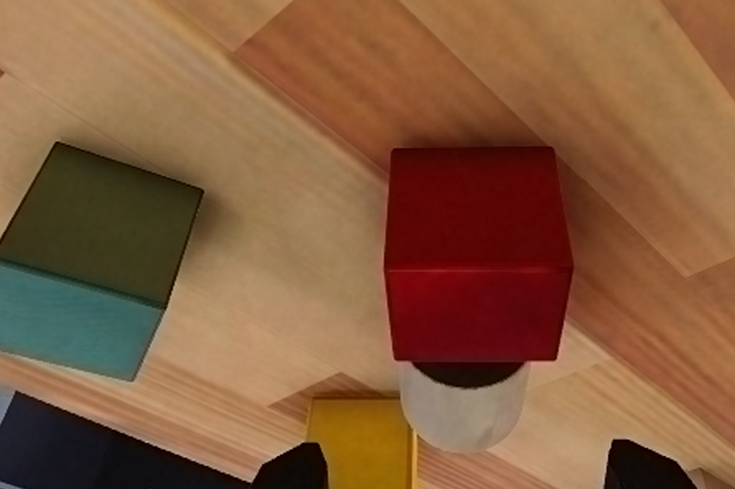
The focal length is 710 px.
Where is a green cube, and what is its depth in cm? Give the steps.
Location: (114, 265)
Opposite edges: (52, 363), (117, 161)
Size in pixels = sqrt((117 - 52)^2 + (363 - 161)^2) = 212 px
Physical size ≈ 4.0 cm
Depth = focal length * physical size / size in pixels = 710 * 4.0 / 212 = 13.4 cm
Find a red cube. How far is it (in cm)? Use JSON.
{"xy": [505, 280], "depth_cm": 11.4}
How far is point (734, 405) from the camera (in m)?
0.202
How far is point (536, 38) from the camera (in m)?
0.116
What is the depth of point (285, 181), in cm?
14.1
